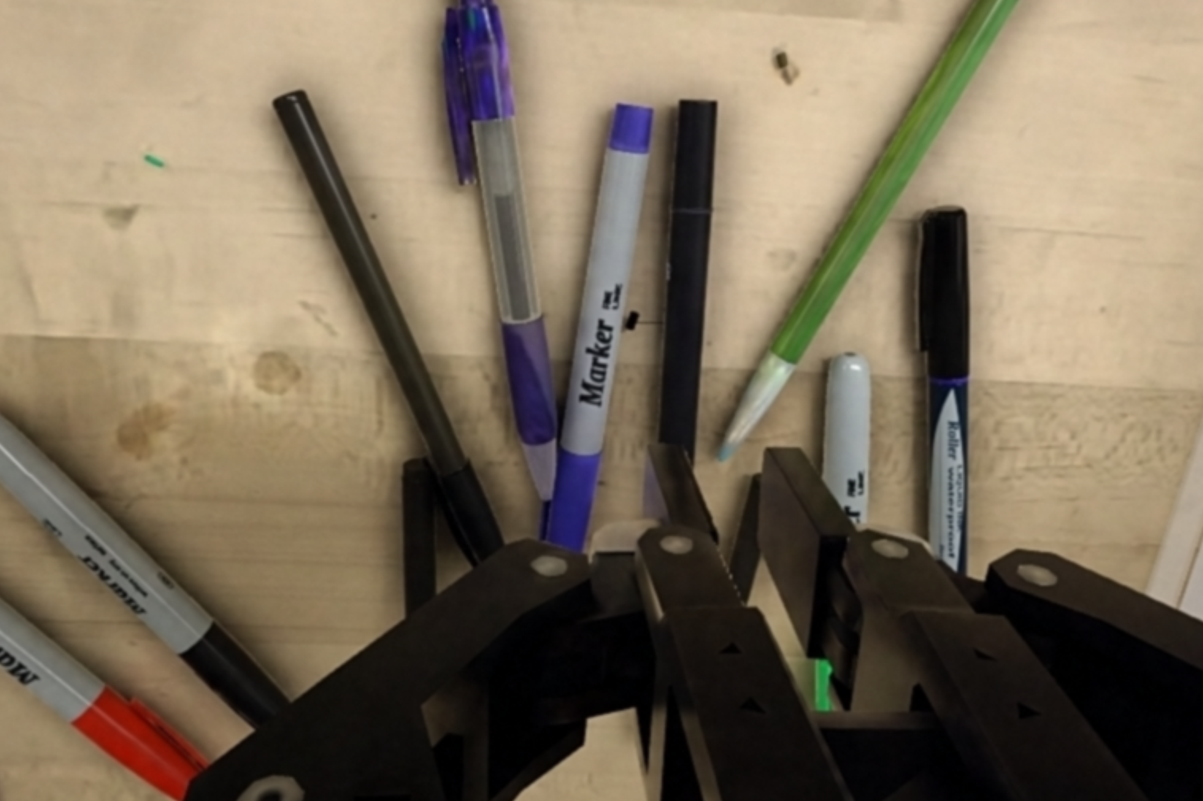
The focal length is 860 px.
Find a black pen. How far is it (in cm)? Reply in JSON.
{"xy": [403, 354], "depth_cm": 22.1}
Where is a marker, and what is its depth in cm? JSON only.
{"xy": [610, 222], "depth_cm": 21.2}
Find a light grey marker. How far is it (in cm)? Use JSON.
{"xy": [0, 449], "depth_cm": 22.1}
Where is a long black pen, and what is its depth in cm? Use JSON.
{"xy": [684, 222], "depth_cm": 21.3}
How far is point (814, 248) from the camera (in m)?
0.227
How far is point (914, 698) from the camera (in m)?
0.099
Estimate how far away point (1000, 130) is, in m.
0.220
